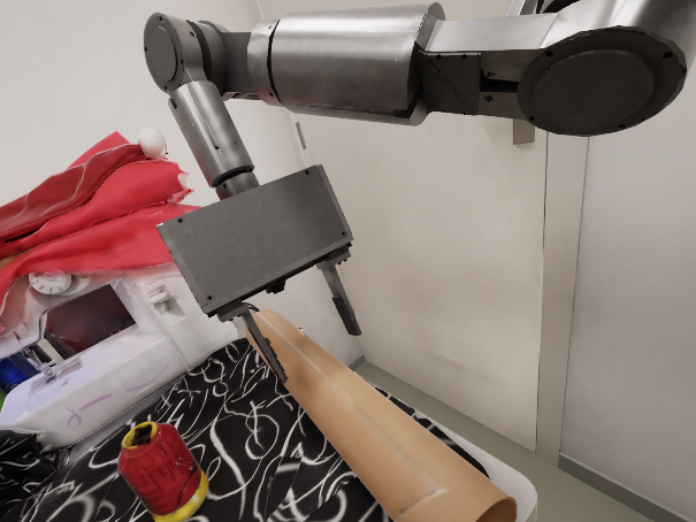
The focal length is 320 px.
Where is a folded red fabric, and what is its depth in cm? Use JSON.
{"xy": [153, 179], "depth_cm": 47.6}
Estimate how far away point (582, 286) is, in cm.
69.4
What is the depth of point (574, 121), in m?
0.201
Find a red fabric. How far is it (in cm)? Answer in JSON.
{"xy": [127, 232], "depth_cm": 45.4}
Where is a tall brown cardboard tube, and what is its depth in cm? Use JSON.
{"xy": [433, 511], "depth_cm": 20.7}
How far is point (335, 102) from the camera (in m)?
0.243
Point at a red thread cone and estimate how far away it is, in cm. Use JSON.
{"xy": [145, 470], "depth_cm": 28.9}
